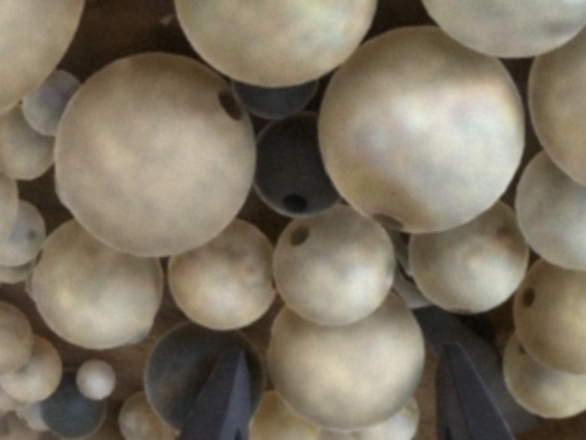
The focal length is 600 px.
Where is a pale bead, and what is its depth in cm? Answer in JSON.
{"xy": [182, 167], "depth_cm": 6.4}
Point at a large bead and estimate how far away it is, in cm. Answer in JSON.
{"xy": [412, 156], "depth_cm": 6.0}
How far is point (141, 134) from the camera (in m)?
0.062
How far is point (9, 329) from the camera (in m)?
0.132
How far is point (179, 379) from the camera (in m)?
0.119
